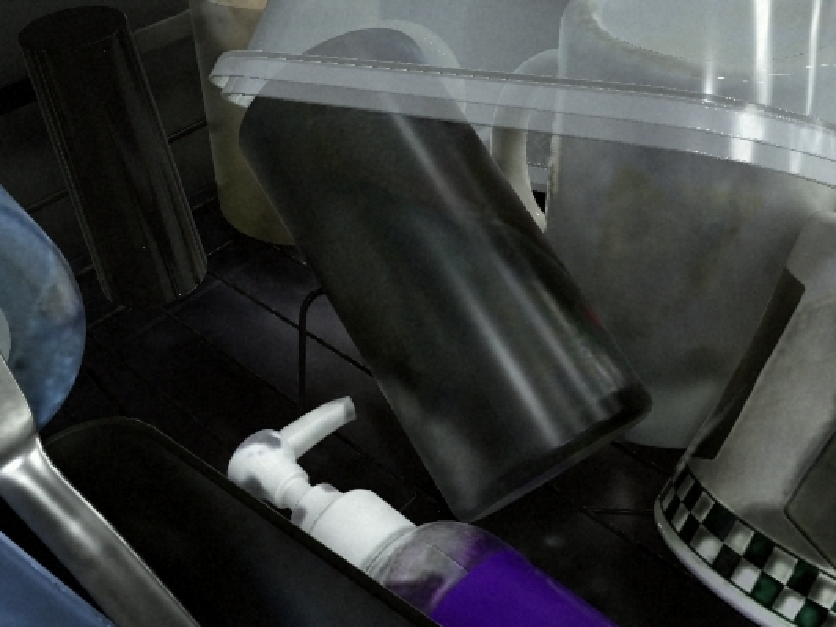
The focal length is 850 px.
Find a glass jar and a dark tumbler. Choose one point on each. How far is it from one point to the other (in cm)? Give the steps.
Glass jar: pixel (120, 134), depth ≈ 29.4 cm
Dark tumbler: pixel (508, 343), depth ≈ 21.2 cm
Difference across the image ≈ 14.2 cm
Depth difference = 29.4 - 21.2 = 8.2 cm
Straight-line distance = √(difference across the image² + depth difference²) = √(14.2² + 8.2²) = 16.4 cm
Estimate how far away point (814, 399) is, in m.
0.18
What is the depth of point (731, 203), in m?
0.21
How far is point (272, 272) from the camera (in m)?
0.40
